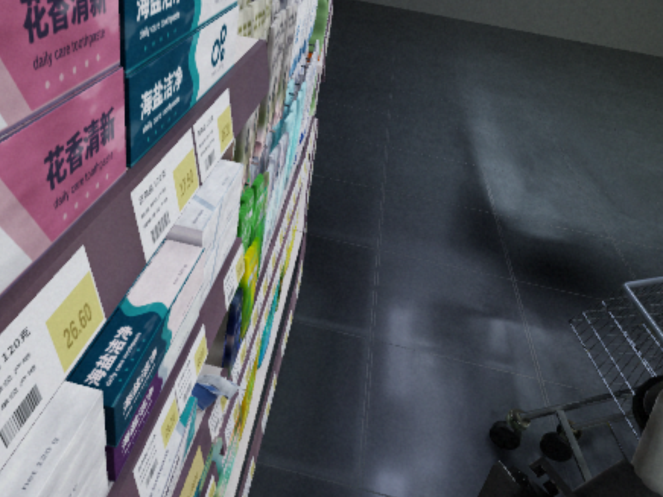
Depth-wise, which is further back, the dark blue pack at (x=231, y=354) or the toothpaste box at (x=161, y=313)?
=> The dark blue pack
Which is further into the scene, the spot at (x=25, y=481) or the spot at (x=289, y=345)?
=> The spot at (x=289, y=345)
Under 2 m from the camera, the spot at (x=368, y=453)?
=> Yes
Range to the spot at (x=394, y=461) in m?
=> 1.54 m
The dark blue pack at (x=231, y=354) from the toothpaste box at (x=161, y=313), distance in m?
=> 0.40 m
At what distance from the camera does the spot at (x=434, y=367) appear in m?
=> 1.89 m
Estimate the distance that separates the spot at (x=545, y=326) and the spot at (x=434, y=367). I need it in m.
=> 0.58 m
